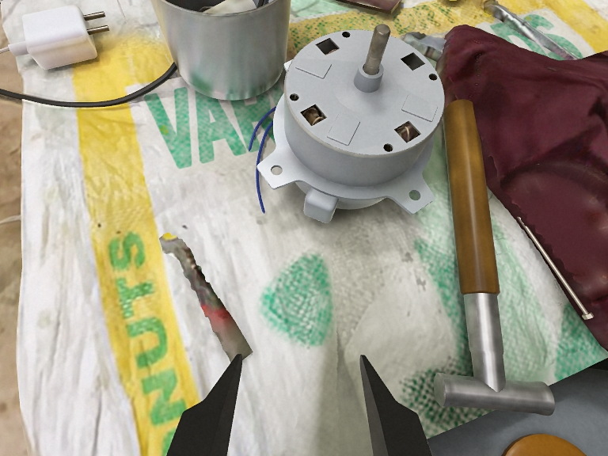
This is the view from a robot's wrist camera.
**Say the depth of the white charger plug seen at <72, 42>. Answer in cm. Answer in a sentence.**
The camera is separated from the white charger plug seen at <72, 42> by 27.5 cm.

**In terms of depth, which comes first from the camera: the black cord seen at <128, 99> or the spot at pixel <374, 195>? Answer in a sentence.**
Depth-wise, of the black cord seen at <128, 99> and the spot at pixel <374, 195>, the nearer is the spot at pixel <374, 195>.

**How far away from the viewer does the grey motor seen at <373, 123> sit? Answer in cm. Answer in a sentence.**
In camera coordinates, the grey motor seen at <373, 123> has a depth of 19.1 cm.

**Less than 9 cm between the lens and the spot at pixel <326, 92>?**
No.

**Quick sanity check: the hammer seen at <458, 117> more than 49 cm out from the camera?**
No.

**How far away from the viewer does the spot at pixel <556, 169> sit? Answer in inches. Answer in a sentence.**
The spot at pixel <556, 169> has a depth from the camera of 10.5 in.

